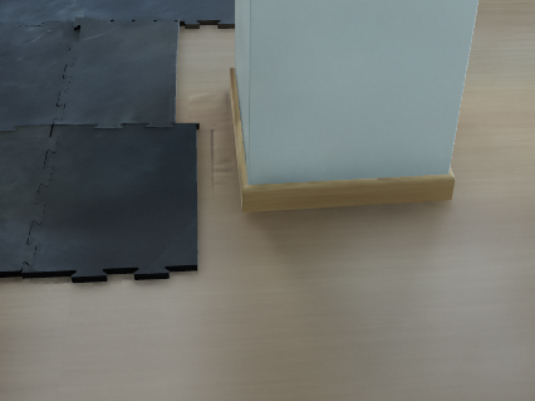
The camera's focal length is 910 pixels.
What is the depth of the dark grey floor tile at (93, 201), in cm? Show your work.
Physical size: about 33.9 cm
Edge pixels: (36, 201), (197, 203)
Size in pixels = sqrt((197 - 36)^2 + (203 - 201)^2) = 161 px
Depth = focal length * physical size / size in pixels = 910 * 33.9 / 161 = 191.6 cm
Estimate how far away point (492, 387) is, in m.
1.656
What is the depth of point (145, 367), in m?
1.634
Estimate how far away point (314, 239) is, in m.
1.938
